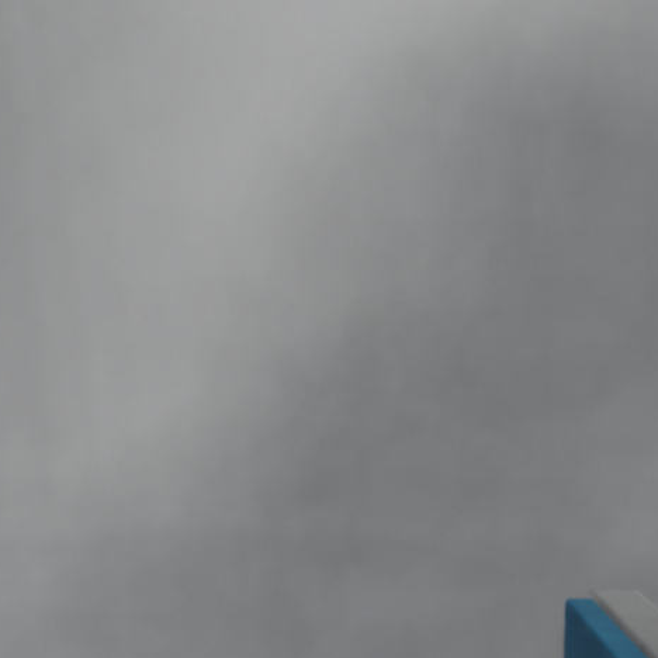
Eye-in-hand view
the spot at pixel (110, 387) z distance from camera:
0.236 metres.
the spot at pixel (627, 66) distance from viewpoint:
0.219 metres.
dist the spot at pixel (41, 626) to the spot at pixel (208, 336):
0.067 metres.
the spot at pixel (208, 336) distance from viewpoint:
0.233 metres.
